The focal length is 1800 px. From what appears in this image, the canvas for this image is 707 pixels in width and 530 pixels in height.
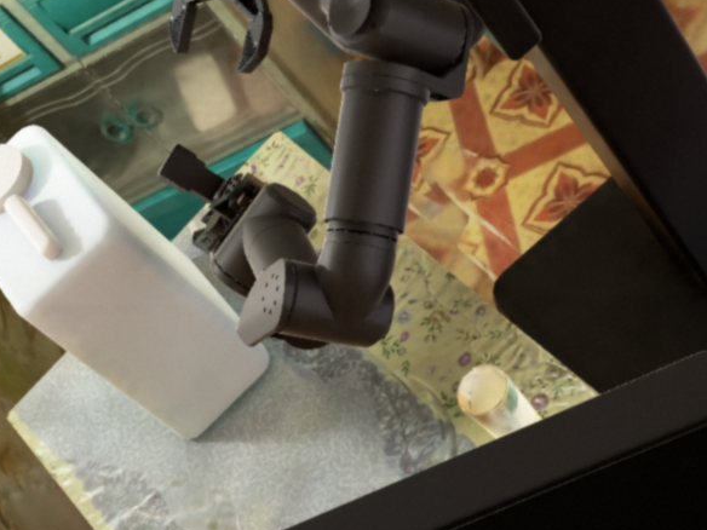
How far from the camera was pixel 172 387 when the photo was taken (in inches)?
95.13

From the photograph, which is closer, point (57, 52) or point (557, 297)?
point (557, 297)

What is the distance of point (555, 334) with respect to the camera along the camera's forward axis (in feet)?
9.31

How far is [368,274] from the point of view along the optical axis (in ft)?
5.97

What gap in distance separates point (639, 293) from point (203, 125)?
0.98 meters

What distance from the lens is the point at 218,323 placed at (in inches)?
94.57

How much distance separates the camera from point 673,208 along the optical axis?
2511 millimetres

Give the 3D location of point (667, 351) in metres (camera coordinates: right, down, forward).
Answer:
(0.476, 0.131, 2.720)

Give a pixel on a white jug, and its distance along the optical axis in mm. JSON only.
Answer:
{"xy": [70, 283], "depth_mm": 2230}

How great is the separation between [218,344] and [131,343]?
5.32 inches

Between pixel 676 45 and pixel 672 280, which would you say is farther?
pixel 672 280

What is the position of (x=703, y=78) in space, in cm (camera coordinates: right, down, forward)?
(46.5, -24.8, 238.6)

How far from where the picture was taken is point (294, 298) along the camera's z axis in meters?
1.83

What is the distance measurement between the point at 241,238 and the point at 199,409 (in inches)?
17.63

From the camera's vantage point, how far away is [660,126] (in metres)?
2.40

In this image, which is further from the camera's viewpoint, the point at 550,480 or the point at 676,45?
the point at 676,45

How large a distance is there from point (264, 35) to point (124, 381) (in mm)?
503

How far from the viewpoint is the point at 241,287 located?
209.6cm
